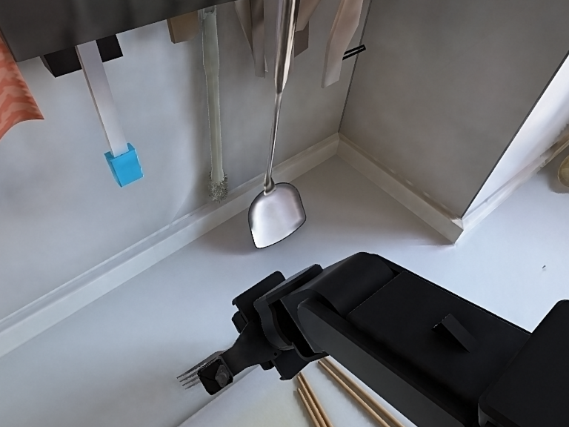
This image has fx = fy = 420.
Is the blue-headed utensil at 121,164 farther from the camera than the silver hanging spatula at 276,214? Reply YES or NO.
NO
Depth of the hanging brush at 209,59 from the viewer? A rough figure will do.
approx. 45 cm
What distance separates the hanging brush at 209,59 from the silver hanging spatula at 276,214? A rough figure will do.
approx. 26 cm
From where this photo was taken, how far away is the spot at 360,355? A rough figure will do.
approx. 27 cm
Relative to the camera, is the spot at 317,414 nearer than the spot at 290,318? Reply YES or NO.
NO
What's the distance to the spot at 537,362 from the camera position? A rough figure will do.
approx. 19 cm
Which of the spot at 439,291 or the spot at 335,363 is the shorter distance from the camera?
the spot at 439,291
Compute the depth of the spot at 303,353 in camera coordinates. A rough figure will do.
approx. 39 cm
